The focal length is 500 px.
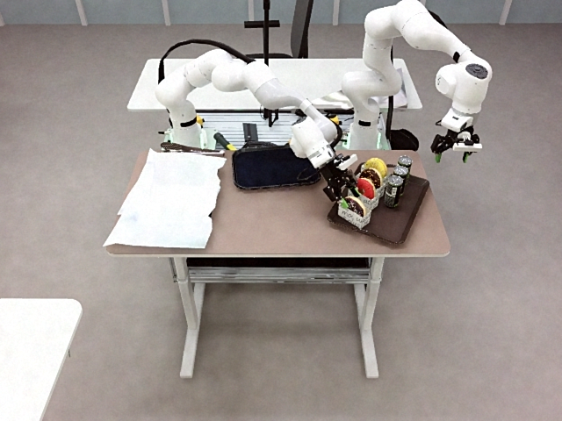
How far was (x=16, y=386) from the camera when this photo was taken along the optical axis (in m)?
1.362

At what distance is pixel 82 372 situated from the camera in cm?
232.9

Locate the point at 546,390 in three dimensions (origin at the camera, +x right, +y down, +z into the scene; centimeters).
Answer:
(121.0, 82.2, 225.8)

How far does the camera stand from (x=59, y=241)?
2.959 meters

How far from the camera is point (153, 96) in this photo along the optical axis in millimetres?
2768

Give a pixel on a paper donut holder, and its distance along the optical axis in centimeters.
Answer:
[356,221], 176.4 centimeters

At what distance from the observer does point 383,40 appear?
1.922 meters

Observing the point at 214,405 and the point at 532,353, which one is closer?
the point at 214,405

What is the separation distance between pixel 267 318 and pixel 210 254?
0.967 metres

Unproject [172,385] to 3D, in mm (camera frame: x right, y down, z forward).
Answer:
(-499, 805, 2280)

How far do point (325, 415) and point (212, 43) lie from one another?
1645 mm

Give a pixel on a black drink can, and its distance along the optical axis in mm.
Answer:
[392, 181], 1778 mm

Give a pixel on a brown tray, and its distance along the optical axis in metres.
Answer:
(385, 226), 1.775 metres

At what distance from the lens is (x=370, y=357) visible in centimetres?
234.3

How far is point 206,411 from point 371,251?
1.100 m

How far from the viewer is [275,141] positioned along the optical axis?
2.435 m

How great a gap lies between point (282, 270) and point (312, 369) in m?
0.534

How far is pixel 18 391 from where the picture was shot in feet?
4.432

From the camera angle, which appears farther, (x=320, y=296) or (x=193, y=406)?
(x=320, y=296)

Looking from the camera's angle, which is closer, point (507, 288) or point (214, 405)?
point (214, 405)

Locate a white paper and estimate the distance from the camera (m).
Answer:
(173, 188), 1.922 m
